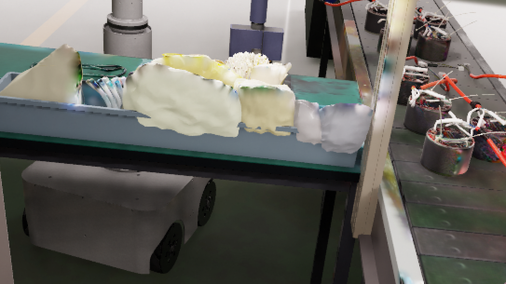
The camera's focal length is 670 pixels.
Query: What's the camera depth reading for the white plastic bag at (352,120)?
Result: 148 centimetres
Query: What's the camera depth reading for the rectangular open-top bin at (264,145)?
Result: 156 centimetres
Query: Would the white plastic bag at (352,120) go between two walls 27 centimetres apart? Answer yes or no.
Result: yes
